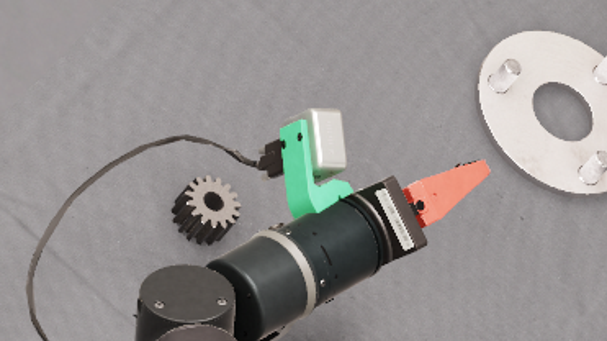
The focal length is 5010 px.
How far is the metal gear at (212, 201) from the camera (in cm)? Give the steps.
Real size ≈ 4.4 cm
Edges: (187, 232), (228, 183)
Apparent size = sqrt((228 - 187)^2 + (232 - 183)^2) = 64 px
Depth = focal length * real size / apparent size = 5010 * 4.4 / 64 = 344.4 cm
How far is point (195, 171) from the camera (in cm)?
348.3
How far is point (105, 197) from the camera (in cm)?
343.3
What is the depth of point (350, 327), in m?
3.477
